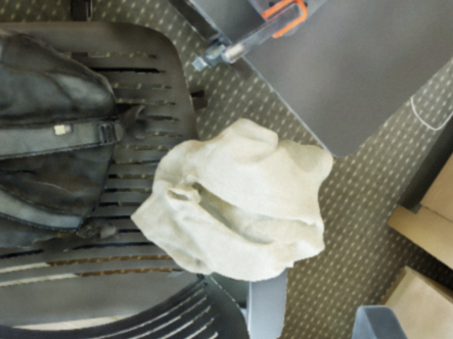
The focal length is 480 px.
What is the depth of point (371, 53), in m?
0.541
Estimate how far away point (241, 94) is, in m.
1.233
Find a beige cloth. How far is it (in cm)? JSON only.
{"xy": [265, 189], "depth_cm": 57.8}
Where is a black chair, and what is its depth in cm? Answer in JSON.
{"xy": [42, 307], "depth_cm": 85.4}
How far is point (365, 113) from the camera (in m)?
0.560
